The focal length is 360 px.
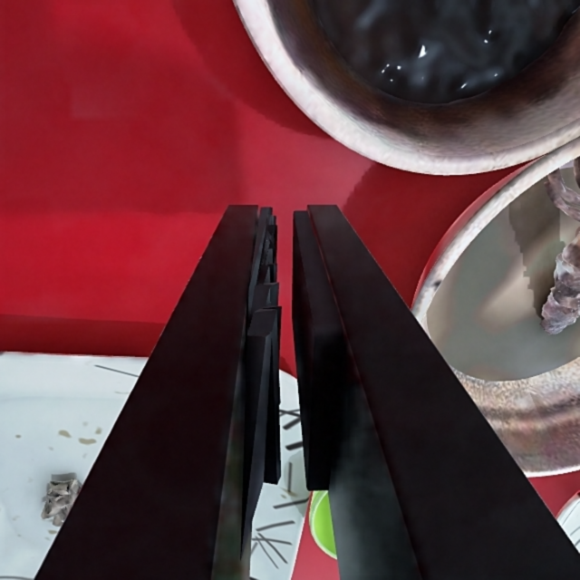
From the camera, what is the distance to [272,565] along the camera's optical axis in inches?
9.01

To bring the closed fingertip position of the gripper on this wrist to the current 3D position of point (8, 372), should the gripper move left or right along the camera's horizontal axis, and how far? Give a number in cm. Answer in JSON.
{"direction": "left", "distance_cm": 11.5}

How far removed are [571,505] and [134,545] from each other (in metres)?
0.288

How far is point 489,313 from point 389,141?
104 millimetres

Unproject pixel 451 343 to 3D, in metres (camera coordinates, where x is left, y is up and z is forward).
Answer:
(-0.076, -0.025, 0.170)

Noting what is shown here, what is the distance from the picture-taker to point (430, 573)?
0.058ft

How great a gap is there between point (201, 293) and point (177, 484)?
24 millimetres

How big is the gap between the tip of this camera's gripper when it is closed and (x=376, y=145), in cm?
4.4

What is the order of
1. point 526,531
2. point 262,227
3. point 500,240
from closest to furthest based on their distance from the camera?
point 526,531
point 262,227
point 500,240

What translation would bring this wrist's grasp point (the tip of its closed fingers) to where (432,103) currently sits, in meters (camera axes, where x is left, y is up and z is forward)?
(-0.049, 0.057, 0.037)

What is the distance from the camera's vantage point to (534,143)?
0.329 feet

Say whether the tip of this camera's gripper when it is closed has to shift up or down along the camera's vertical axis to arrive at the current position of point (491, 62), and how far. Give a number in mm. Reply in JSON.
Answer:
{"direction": "up", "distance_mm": 68}

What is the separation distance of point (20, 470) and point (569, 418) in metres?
0.281

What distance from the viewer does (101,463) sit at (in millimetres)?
23

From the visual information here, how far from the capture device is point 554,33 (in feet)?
0.377

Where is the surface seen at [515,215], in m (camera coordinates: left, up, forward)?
(-0.089, 0.030, 0.144)

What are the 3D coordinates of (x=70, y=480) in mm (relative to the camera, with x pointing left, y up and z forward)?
(118, -102, 195)

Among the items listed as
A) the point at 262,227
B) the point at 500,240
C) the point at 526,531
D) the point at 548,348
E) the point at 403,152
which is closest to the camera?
the point at 526,531

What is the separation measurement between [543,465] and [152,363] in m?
0.199

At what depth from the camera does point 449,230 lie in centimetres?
13.1

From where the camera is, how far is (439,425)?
0.026 meters

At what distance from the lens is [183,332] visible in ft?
0.116

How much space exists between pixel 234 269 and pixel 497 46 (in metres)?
0.125

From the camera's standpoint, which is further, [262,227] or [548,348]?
[548,348]

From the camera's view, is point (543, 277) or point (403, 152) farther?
point (543, 277)

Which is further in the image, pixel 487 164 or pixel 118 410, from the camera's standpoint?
pixel 118 410

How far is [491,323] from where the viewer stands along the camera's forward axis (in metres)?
0.167
